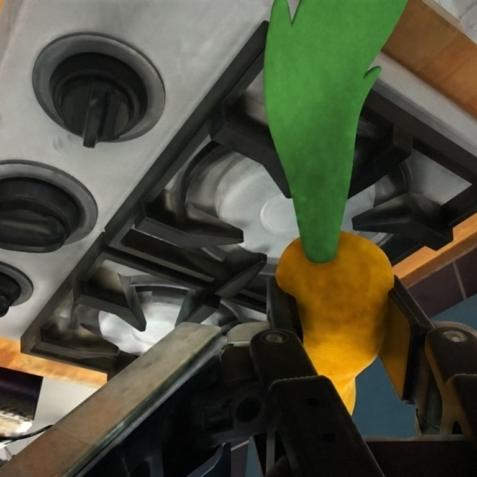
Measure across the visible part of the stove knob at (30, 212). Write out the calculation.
Real span ≈ 3.4 cm
Opposite edges: (27, 252), (33, 178)
Span in the image = sqrt((33 - 27)^2 + (252 - 178)^2) = 74 px
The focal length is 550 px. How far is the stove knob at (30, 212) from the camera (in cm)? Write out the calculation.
Distance = focal length * real span / span in the image = 550 * 3.4 / 74 = 25.3 cm
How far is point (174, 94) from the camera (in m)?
0.214
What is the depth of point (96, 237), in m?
0.284
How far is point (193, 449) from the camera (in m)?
0.120
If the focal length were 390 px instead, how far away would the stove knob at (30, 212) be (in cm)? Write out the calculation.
Distance = focal length * real span / span in the image = 390 * 3.4 / 74 = 17.9 cm
